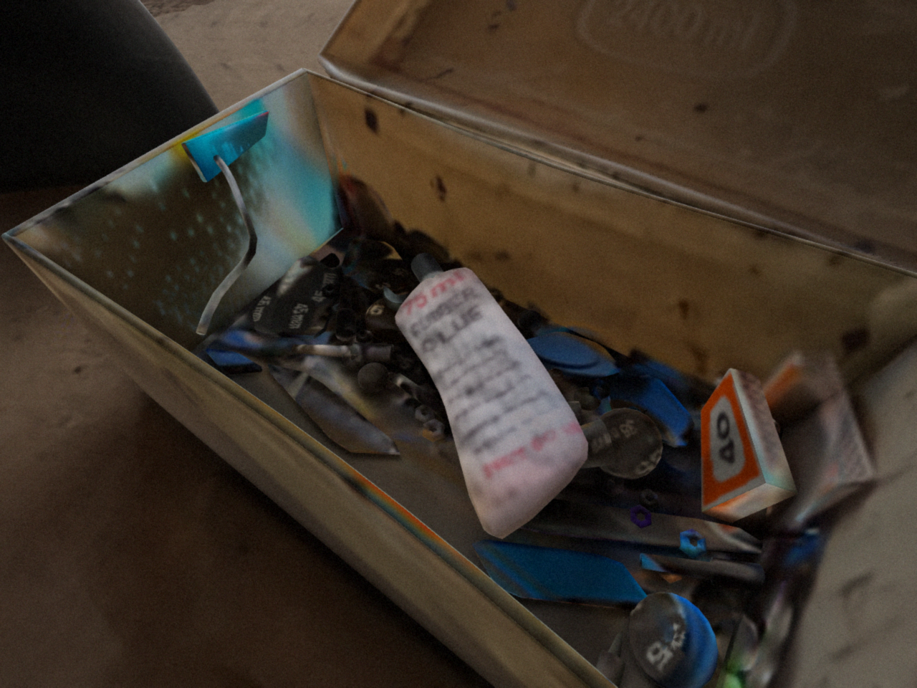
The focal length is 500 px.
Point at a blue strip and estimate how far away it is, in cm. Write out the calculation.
Pixel: (572, 573)
Edge pixels: (483, 565), (640, 586)
Apparent size = √((640 - 483)² + (586 - 565)²) = 158 px
True size ≈ 6.4 cm
Distance = focal length × true size / apparent size = 500 × 6.4 / 158 = 20.3 cm
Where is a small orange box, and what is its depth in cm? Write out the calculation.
Pixel: (735, 408)
Edge pixels: (712, 392), (753, 513)
Apparent size = √((753 - 712)² + (513 - 392)²) = 128 px
True size ≈ 5.7 cm
Distance = focal length × true size / apparent size = 500 × 5.7 / 128 = 22.3 cm
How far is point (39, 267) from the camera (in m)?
0.185
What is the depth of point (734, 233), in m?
0.204
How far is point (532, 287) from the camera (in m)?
0.289
